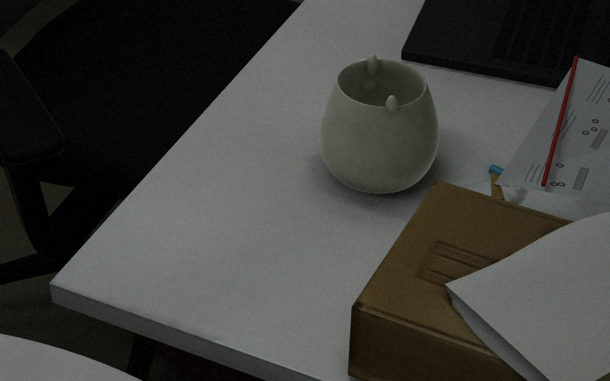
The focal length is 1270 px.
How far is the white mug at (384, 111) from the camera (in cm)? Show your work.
Actual size ≈ 13.4 cm
Opposite edges: (361, 191), (400, 62)
Apparent size = sqrt((400 - 361)^2 + (191 - 62)^2) = 135 px
Depth = focal length * actual size / apparent size = 1270 * 13.4 / 135 = 126.1 cm
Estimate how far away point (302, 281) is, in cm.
115.3
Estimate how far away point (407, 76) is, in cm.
126.0
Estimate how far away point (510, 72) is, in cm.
139.4
